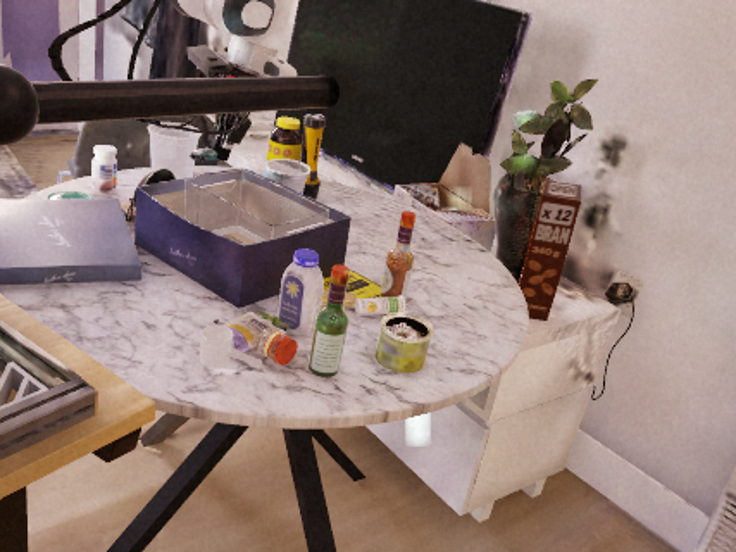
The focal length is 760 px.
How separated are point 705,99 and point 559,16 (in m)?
0.47

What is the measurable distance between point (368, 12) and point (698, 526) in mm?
1714

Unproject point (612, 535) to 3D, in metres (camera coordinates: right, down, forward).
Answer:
(0.657, 0.697, 2.057)

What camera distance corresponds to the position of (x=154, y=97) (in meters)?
0.54

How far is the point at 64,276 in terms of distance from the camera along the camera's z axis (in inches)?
49.32

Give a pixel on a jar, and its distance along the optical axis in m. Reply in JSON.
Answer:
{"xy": [271, 337], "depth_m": 1.143}

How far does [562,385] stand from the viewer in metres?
1.89

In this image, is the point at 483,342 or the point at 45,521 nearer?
the point at 483,342

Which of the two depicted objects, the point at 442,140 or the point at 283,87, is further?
the point at 442,140

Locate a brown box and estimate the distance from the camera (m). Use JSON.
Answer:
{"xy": [540, 282], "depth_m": 1.721}

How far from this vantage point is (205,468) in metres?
1.54

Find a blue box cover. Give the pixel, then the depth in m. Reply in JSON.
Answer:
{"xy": [14, 240], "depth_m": 1.304}

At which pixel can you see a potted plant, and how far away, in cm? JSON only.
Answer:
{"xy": [530, 173], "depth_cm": 176.0}

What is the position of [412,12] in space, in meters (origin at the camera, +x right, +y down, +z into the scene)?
(0.127, -0.749, 2.163)

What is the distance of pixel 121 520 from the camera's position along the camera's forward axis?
179.3 centimetres

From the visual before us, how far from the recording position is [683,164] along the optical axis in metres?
1.88

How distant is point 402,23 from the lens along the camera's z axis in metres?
2.20

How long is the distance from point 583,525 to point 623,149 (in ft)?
3.32

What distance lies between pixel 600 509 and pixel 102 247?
61.22 inches

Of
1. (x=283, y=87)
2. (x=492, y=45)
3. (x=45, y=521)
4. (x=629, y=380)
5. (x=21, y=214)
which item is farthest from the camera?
(x=629, y=380)

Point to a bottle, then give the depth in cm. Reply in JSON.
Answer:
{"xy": [300, 321], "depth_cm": 123.0}

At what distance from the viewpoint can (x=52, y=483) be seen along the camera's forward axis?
1856 millimetres
